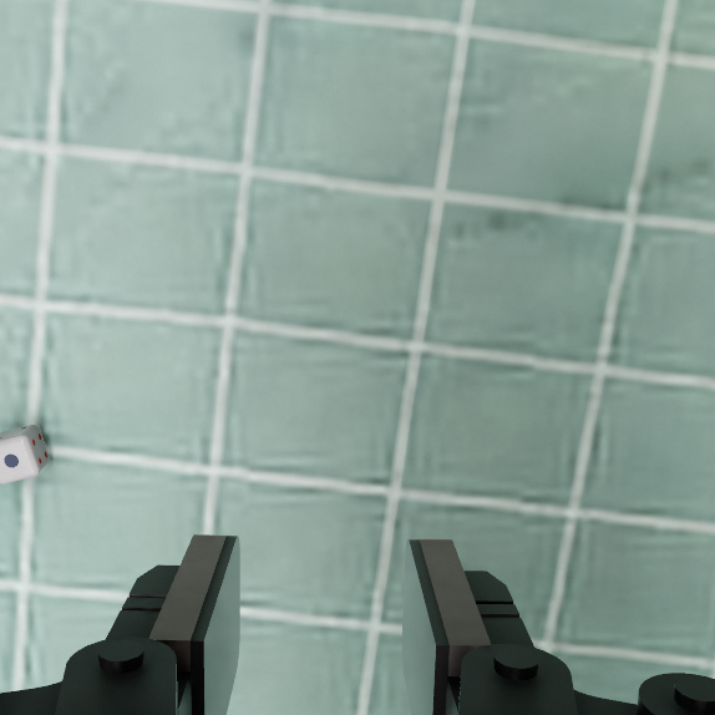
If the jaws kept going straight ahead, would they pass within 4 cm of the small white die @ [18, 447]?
No.
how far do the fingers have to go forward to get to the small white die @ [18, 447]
The small white die @ [18, 447]: 10 cm.
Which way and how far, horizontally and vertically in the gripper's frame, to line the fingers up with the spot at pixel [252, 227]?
Move the gripper 2 cm to the left and 5 cm up.
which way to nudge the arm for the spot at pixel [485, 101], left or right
For the spot at pixel [485, 101], it's right.
